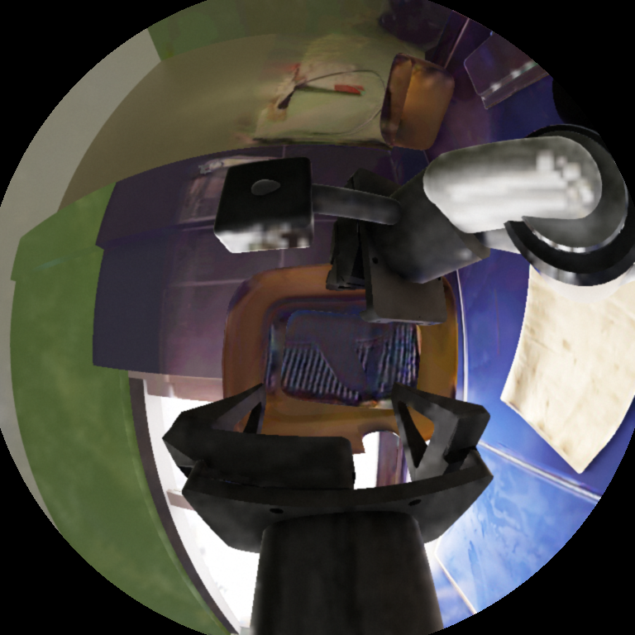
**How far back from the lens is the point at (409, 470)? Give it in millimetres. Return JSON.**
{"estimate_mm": 111}

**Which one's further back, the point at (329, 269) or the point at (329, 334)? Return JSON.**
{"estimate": "point at (329, 334)"}

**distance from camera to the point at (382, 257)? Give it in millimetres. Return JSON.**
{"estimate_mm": 120}

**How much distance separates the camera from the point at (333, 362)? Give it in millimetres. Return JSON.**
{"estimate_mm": 237}

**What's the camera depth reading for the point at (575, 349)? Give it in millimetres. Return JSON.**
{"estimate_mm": 109}

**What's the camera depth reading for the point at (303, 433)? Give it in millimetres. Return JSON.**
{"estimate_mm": 202}

